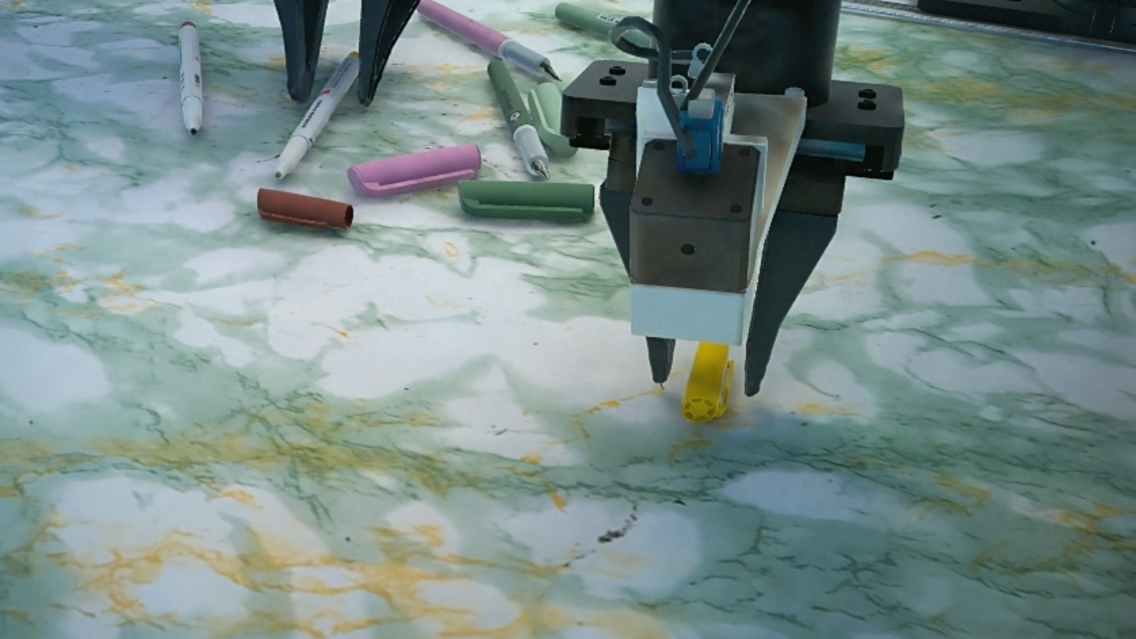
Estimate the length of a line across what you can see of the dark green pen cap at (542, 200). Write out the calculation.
True size ~ 5.6 cm
Edges: (459, 198), (594, 202)
Size in pixels = sqrt((594 - 459)**2 + (202 - 198)**2) = 135 px
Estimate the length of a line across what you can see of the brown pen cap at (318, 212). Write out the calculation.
True size ~ 4.1 cm
Edges: (257, 202), (353, 218)
Size in pixels = sqrt((353 - 257)**2 + (218 - 202)**2) = 97 px
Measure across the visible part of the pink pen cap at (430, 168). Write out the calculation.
True size ~ 5.8 cm
Edges: (350, 185), (480, 159)
Size in pixels = sqrt((480 - 350)**2 + (185 - 159)**2) = 133 px
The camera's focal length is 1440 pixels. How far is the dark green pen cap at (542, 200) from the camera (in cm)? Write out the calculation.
Distance from the camera = focal length * true size / size in pixels = 1440 * 5.6 / 135 = 59.7 cm
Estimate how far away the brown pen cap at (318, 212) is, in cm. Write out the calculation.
Distance from the camera = focal length * true size / size in pixels = 1440 * 4.1 / 97 = 60.9 cm
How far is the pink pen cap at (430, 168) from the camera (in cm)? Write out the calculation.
Distance from the camera = focal length * true size / size in pixels = 1440 * 5.8 / 133 = 62.8 cm
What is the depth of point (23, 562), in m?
0.433
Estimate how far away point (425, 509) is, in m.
0.450
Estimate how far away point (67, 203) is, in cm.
62.4
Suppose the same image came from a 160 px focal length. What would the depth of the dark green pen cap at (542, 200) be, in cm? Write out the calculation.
Distance from the camera = focal length * true size / size in pixels = 160 * 5.6 / 135 = 6.6 cm
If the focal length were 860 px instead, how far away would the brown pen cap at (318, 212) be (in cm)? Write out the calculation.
Distance from the camera = focal length * true size / size in pixels = 860 * 4.1 / 97 = 36.4 cm
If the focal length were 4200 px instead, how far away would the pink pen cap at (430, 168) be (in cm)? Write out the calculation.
Distance from the camera = focal length * true size / size in pixels = 4200 * 5.8 / 133 = 183.2 cm
